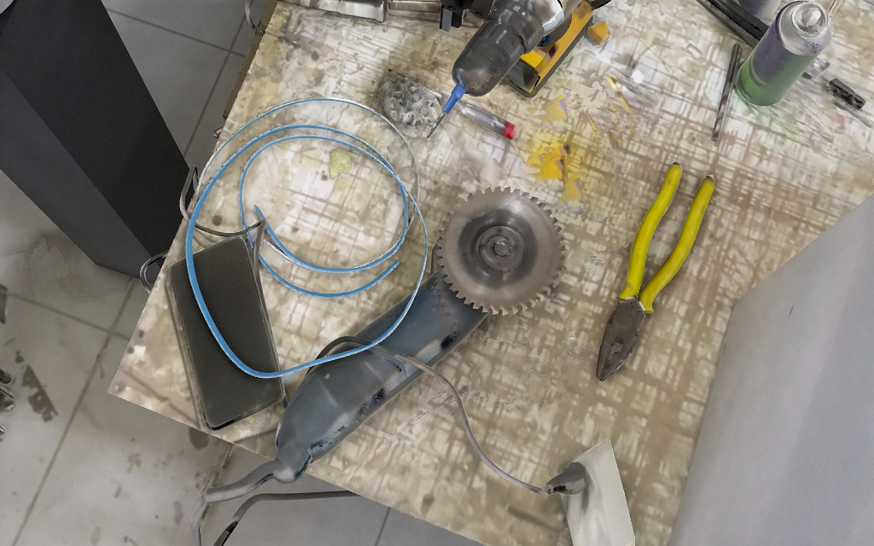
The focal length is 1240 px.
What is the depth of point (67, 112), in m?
1.240
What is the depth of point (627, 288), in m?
1.128
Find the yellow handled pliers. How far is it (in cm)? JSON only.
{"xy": [629, 309], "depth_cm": 112.5}
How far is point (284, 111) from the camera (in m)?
1.170
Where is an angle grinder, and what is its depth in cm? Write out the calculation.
Position in the image: (499, 248)
Endpoints: (445, 356), (528, 198)
Apparent span = sqrt((528 - 445)^2 + (356 - 198)^2) = 178 px
Real span ≈ 15.5 cm
Depth = focal length * real span / apparent span = 1240 * 15.5 / 178 = 108.0 cm
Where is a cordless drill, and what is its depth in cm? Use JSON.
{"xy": [531, 31], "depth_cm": 98.3}
